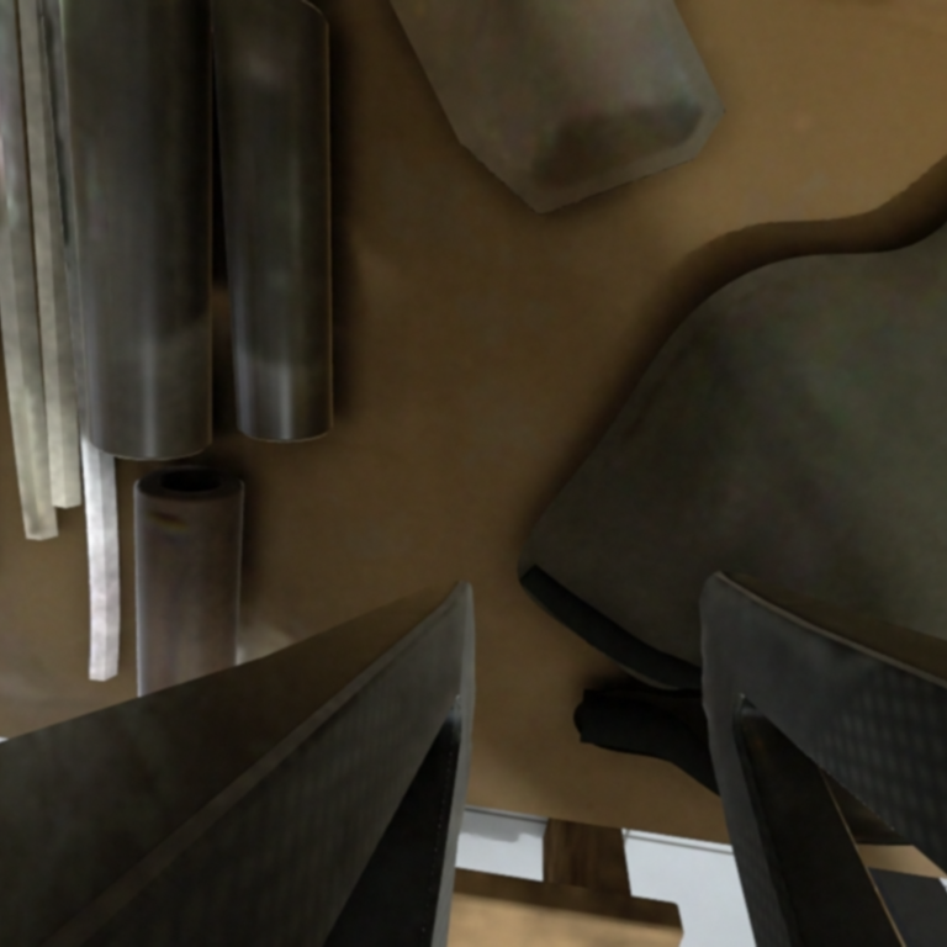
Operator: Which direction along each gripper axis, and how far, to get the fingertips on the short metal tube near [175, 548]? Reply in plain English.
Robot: In the end effector's frame, the offset from the fingertips to the short metal tube near [175, 548] is 76 mm left, 12 mm down and 42 mm forward.
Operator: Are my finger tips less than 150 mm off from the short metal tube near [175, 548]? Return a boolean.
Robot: true
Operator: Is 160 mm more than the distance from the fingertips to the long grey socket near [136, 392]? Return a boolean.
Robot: true
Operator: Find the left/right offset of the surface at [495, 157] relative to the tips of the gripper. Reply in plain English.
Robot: From here, 14 mm left.
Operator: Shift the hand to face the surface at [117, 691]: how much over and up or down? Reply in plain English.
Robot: The move is 110 mm left and 60 mm down.
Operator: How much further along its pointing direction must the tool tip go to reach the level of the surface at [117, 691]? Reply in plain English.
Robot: Around 60 mm forward.
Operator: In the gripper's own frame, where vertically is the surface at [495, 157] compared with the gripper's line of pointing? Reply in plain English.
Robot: Estimate: 58 mm up.
